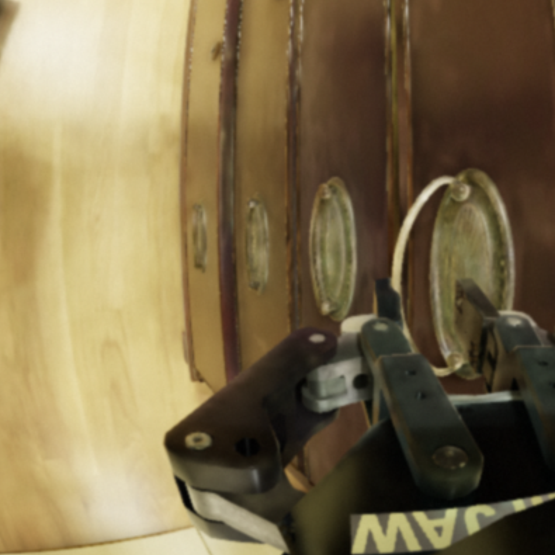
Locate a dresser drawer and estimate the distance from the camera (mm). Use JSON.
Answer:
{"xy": [224, 364], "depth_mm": 569}

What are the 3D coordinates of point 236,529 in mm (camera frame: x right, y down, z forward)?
(-10, 52, 80)

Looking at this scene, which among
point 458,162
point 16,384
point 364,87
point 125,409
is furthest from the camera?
point 125,409

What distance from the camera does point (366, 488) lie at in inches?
2.78

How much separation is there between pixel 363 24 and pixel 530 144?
0.542ft

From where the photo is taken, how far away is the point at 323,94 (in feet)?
1.02

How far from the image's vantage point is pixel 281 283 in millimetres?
408

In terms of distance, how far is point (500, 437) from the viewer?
0.08 m

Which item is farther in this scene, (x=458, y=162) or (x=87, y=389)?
(x=87, y=389)

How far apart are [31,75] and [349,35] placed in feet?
2.29

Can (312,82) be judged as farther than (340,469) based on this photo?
Yes

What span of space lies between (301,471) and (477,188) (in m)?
0.34

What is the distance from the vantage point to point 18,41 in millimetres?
660

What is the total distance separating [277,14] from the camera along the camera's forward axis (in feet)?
1.26

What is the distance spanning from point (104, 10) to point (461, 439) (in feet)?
3.07

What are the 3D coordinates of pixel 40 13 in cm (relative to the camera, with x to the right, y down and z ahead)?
(-49.4, -48.6, 66.4)

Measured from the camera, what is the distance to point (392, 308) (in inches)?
5.37

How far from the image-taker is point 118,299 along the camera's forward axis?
82.1 cm
